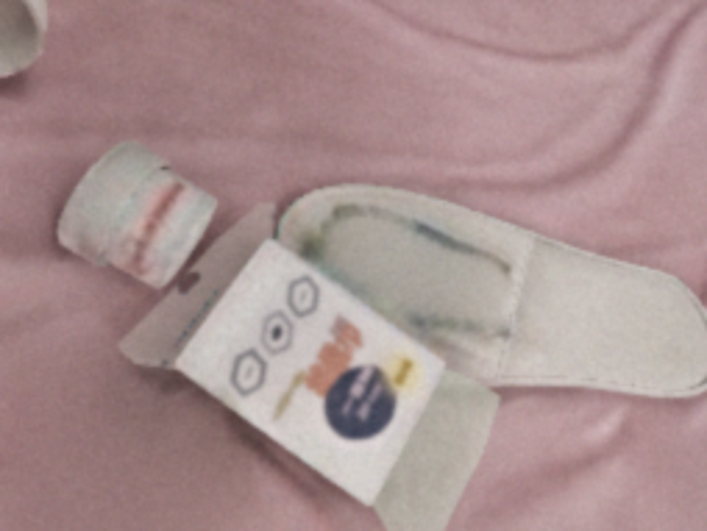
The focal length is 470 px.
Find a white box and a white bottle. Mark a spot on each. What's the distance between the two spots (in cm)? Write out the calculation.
White box: pixel (229, 318), depth ≈ 21.2 cm
White bottle: pixel (165, 204), depth ≈ 19.5 cm
Difference in the image plane ≈ 5.6 cm
Depth difference = 21.2 - 19.5 = 1.7 cm
Total distance = sqrt(difference in the image plane^2 + depth difference^2) = sqrt(5.6^2 + 1.7^2) = 5.9 cm
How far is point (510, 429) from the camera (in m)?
0.238
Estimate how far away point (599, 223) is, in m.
0.319
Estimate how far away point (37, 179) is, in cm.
23.7
